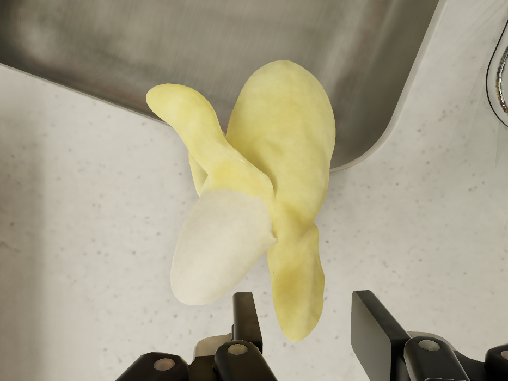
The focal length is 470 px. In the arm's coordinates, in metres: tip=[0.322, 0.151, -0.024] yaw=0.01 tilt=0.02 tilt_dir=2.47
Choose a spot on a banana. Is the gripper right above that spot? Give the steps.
Banana: at (263, 211)
Spot straight below the gripper: (294, 299)
Error right in the image ~ -0.011 m
Error up in the image ~ 0.030 m
Image right, in the arm's axes = (cos(yaw), sin(yaw)) = (cos(0.01), sin(0.01)) = (1.000, 0.010)
Image up, in the arm's axes = (-sin(yaw), cos(yaw)) = (-0.010, 1.000)
Move = error right * image right + error up * image up = -0.011 * (1.000, 0.010) + 0.030 * (-0.010, 1.000) = (-0.011, 0.030) m
Target = tip + move = (0.322, 0.151) + (-0.011, 0.030) = (0.311, 0.181) m
Length of the move = sqrt((-0.011)**2 + 0.030**2) = 0.032 m
Lined up (within 0.02 m)? 0.032 >= 0.02, so no
